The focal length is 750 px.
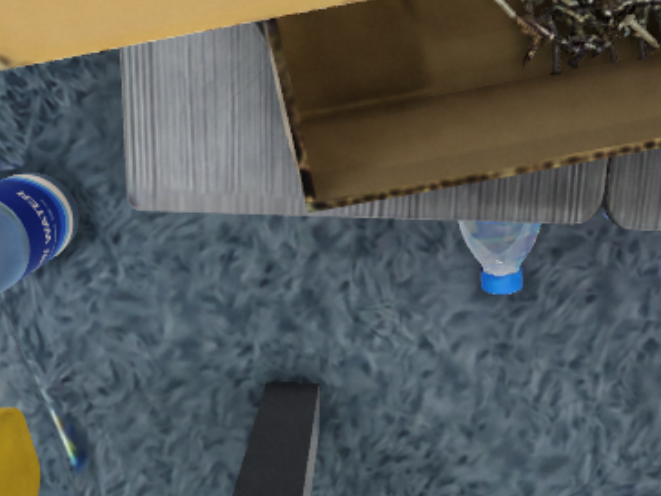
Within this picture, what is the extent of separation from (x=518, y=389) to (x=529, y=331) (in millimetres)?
48

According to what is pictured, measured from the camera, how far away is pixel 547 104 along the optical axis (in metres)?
0.248

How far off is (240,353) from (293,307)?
5.7 cm

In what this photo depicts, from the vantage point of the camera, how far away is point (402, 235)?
0.564 meters

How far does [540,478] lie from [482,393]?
0.093m

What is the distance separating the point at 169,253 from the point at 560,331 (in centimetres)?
30.6

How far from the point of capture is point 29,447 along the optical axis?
0.100 meters

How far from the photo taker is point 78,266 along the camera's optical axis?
0.585 m

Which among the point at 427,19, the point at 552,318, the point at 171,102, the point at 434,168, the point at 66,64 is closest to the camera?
the point at 434,168

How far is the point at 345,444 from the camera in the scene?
61.3 centimetres

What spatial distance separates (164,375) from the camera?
23.66 inches

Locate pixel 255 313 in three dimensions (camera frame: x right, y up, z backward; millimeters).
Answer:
(-58, -50, -585)

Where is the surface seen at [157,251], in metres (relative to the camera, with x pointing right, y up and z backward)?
(-0.132, -0.003, -0.575)

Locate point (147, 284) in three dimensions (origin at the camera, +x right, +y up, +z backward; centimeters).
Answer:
(-14.1, -2.8, -58.6)

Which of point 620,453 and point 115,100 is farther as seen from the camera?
point 620,453

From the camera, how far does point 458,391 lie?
23.22 inches

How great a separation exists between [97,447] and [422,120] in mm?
474

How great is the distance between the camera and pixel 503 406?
23.37 inches

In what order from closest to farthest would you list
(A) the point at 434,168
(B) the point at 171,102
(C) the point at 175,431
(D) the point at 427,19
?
1. (A) the point at 434,168
2. (D) the point at 427,19
3. (B) the point at 171,102
4. (C) the point at 175,431

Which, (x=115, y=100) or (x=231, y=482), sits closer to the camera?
(x=115, y=100)

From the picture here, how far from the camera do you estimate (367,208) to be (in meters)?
0.320

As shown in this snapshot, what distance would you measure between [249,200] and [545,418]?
0.375m

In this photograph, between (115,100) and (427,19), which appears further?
(115,100)
